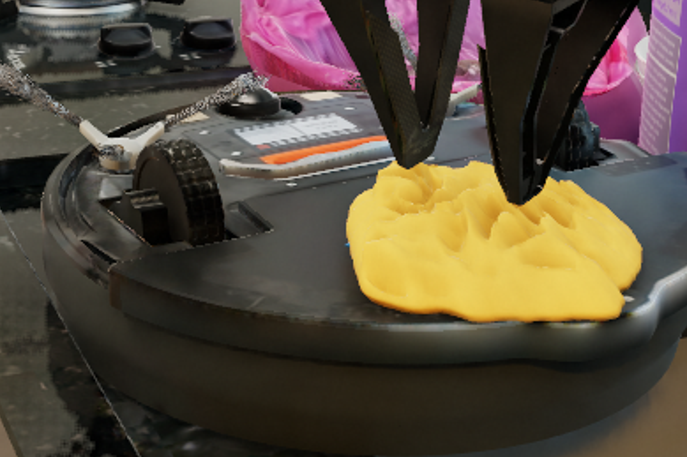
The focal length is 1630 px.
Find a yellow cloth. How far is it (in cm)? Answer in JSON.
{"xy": [564, 260], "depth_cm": 67.8}
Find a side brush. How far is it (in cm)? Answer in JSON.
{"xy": [128, 147], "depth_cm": 82.9}
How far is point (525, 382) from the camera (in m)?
0.692
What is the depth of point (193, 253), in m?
0.711
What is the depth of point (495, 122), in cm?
43.8
